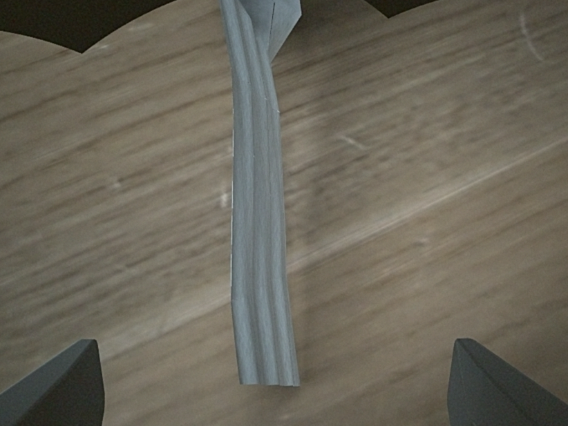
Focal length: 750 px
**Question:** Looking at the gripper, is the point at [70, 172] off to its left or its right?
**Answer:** left

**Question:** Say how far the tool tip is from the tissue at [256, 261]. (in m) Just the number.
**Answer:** 0.026

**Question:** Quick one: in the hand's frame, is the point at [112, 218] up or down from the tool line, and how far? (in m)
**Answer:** down 0.013

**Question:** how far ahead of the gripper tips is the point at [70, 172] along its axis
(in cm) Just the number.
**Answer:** 8.8

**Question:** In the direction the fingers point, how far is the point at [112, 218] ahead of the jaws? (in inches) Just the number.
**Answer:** 3.0

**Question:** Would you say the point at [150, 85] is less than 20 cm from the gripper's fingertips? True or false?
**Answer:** True

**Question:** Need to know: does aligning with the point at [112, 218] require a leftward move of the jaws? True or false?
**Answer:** True

